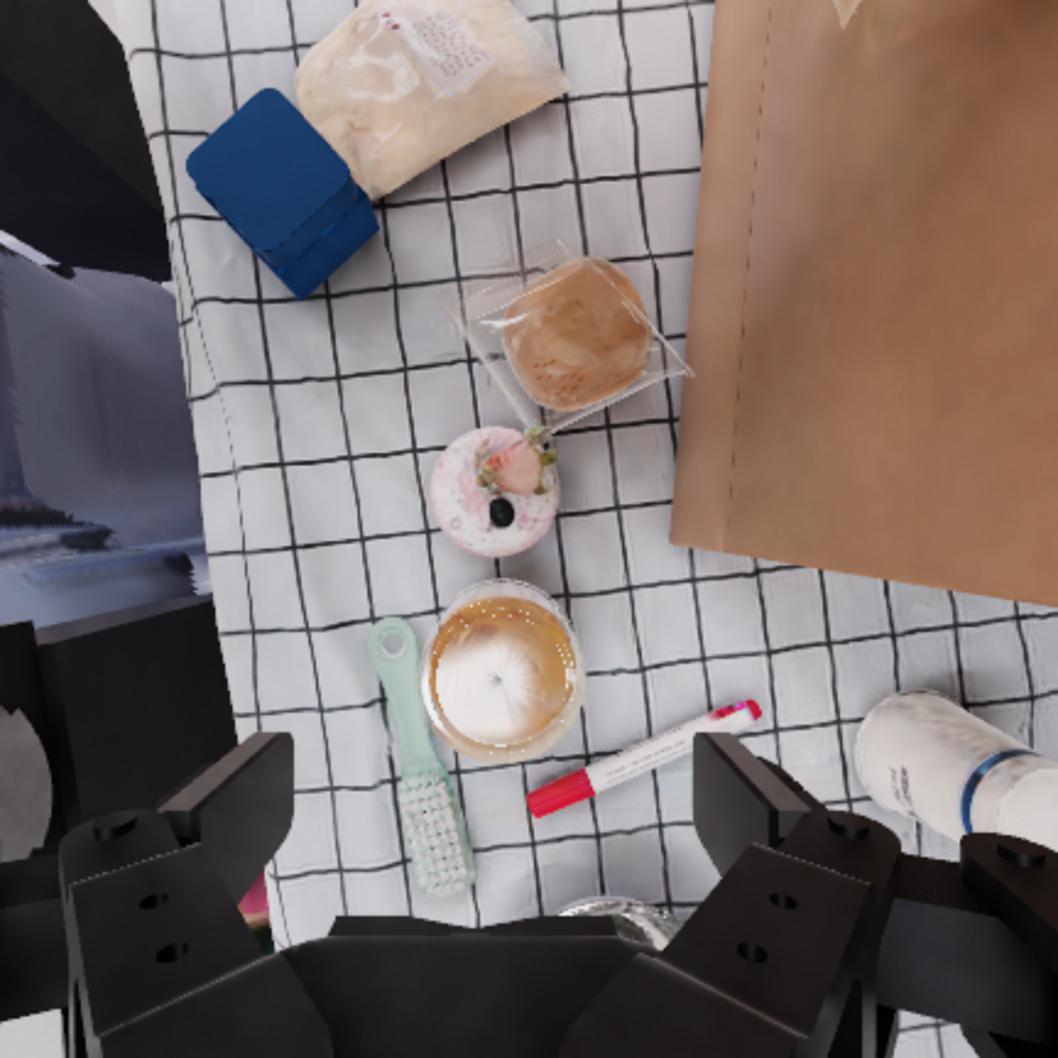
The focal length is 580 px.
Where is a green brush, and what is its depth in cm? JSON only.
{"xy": [442, 841], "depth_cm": 32.8}
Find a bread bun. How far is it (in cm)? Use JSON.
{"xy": [576, 319], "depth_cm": 29.4}
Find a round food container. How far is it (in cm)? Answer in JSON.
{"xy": [515, 642], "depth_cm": 28.0}
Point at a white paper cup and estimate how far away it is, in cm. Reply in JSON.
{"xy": [922, 748], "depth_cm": 30.8}
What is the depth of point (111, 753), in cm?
37.5
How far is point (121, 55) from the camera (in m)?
0.513
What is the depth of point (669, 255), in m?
0.344
